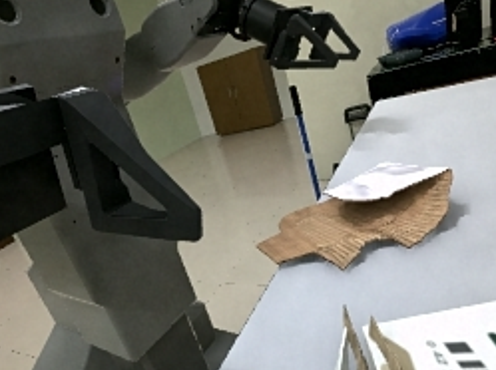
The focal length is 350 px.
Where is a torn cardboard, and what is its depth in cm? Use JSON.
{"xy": [365, 217], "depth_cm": 28.3}
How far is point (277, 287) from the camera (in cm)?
23.7
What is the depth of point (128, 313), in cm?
54.5
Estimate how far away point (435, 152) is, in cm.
37.5
